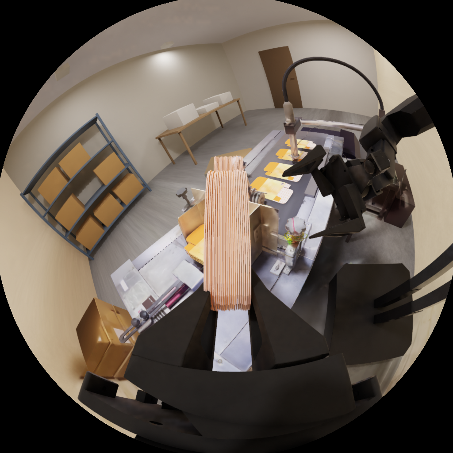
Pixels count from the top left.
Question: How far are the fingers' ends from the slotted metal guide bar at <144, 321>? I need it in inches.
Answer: roughly 14.3 inches

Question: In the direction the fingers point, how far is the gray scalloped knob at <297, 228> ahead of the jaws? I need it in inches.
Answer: 7.7 inches in the pointing direction.

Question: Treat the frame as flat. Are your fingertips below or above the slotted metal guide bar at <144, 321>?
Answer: In the frame, the fingertips are above the slotted metal guide bar at <144, 321>.

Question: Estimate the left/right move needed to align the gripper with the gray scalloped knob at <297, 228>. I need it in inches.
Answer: Maybe 5.4 inches to the right.

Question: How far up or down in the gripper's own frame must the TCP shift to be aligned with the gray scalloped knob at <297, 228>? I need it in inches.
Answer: You'd move 2.8 inches down.

